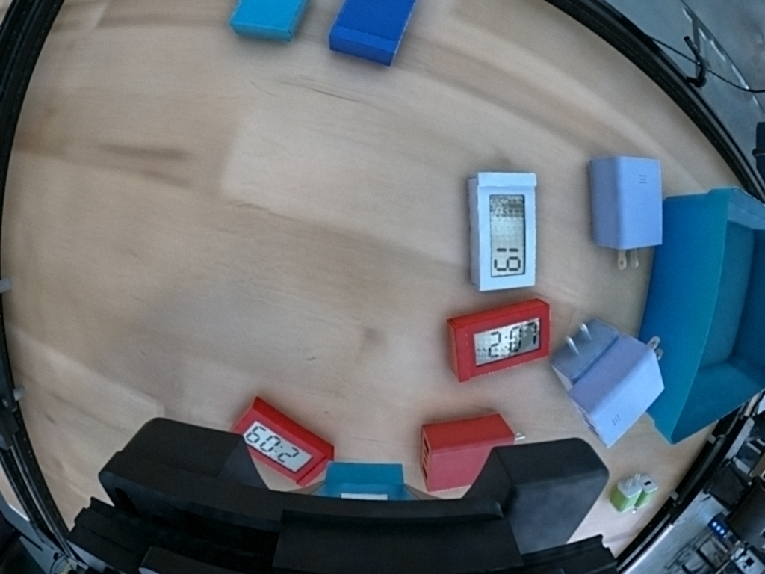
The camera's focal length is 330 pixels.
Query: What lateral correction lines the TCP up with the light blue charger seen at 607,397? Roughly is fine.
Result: right: 13 centimetres
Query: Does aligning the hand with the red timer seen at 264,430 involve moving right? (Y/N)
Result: N
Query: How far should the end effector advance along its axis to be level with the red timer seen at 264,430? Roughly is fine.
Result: approx. 4 centimetres
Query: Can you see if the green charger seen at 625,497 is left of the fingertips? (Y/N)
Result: N
